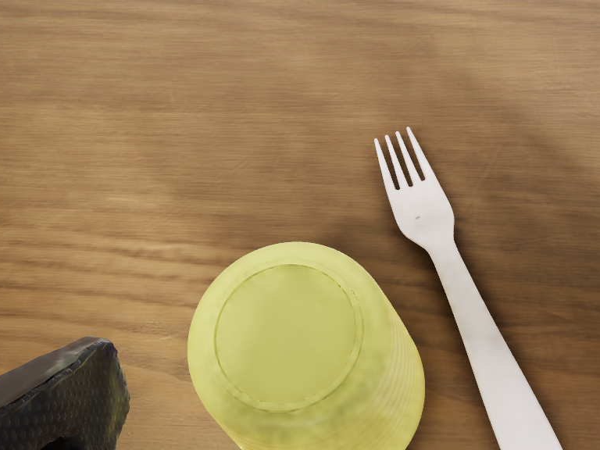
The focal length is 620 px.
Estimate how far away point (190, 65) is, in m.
0.31
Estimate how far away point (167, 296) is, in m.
0.26
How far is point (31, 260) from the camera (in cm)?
27.2
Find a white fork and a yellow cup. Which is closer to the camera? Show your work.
White fork: at (520, 408), depth ≈ 22.9 cm
Yellow cup: at (341, 348), depth ≈ 16.4 cm
Depths: 16.4 < 22.9
Closer to the camera: yellow cup
